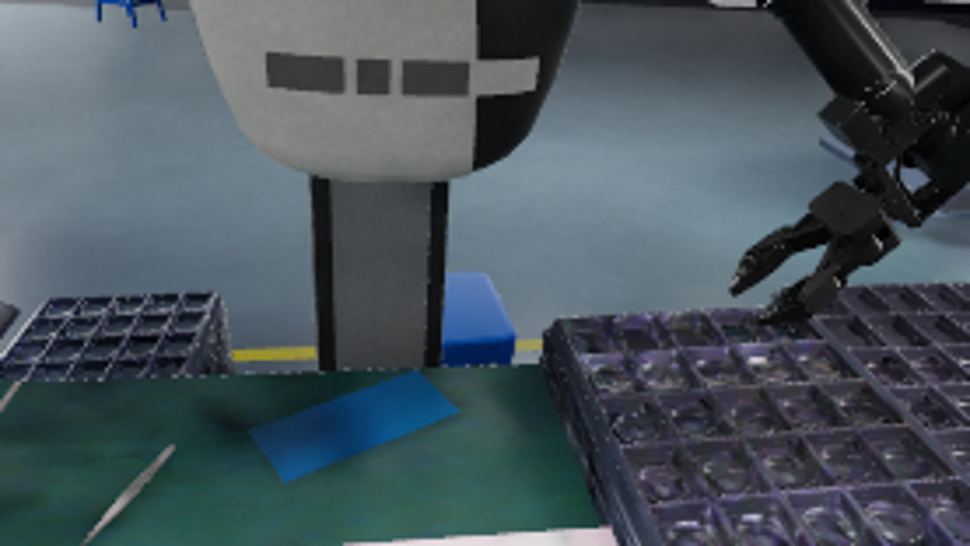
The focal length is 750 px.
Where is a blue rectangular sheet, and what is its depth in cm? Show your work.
Pixel: (327, 428)
Opposite edges: (266, 456), (441, 393)
Span in pixels = sqrt((441 - 266)**2 + (456 - 393)**2) = 186 px
True span ~ 18.6 cm
Depth = focal length * true span / span in pixels = 750 * 18.6 / 186 = 75.0 cm
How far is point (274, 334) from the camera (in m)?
2.137
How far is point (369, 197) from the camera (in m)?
0.781
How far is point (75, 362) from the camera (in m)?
1.195
